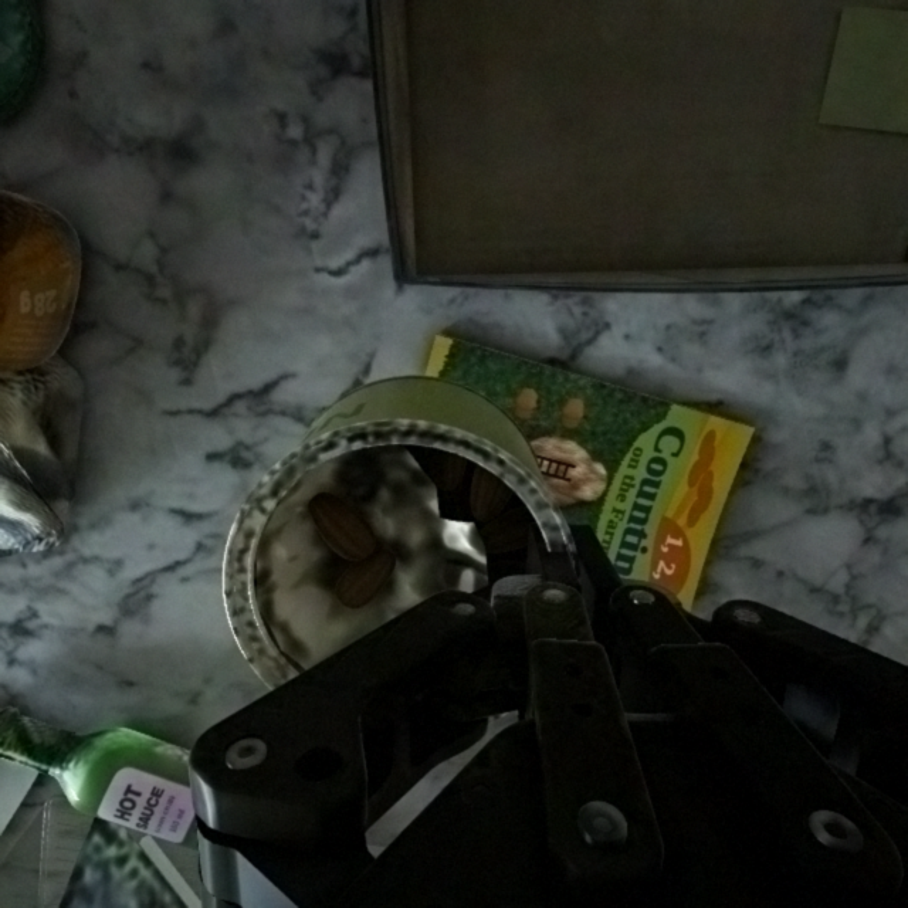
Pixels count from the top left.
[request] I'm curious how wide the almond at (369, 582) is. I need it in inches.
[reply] Around 0.4 in.
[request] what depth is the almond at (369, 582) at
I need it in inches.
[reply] Around 6.6 in.
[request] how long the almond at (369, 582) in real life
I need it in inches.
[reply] Around 0.8 in.
